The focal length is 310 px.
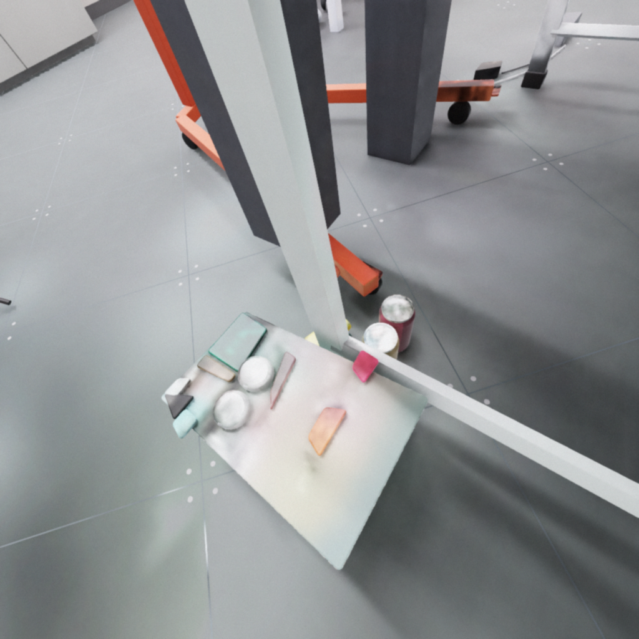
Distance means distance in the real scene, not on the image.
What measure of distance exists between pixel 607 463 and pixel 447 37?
5.286 feet

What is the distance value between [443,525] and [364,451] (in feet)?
0.718

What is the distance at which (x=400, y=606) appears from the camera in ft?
1.425

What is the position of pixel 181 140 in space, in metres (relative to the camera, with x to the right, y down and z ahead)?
(-0.521, -0.677, 1.187)

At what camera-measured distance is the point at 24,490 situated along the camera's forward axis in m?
0.595

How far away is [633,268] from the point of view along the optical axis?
2.107 ft

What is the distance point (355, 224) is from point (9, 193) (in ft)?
4.347

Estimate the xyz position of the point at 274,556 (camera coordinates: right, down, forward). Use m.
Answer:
(-0.069, 0.366, 0.484)

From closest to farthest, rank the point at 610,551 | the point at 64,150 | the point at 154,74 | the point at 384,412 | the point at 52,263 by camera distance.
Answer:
the point at 384,412 → the point at 610,551 → the point at 52,263 → the point at 64,150 → the point at 154,74

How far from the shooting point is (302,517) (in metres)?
0.358

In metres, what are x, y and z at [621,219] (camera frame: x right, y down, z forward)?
(0.683, -0.226, 0.708)

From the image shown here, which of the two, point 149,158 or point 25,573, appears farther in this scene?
point 149,158

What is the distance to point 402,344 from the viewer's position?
59.3 centimetres

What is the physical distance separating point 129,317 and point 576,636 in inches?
38.11

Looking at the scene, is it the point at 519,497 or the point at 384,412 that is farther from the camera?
the point at 519,497

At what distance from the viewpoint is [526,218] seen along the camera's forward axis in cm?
74.9

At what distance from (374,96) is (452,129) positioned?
31.2cm

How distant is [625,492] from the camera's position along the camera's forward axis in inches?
13.18

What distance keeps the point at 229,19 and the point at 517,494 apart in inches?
24.97

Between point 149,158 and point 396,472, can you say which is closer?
point 396,472

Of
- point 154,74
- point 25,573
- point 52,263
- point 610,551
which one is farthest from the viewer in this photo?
point 154,74

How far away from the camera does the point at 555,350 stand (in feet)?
1.907

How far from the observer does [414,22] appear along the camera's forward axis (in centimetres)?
65.3
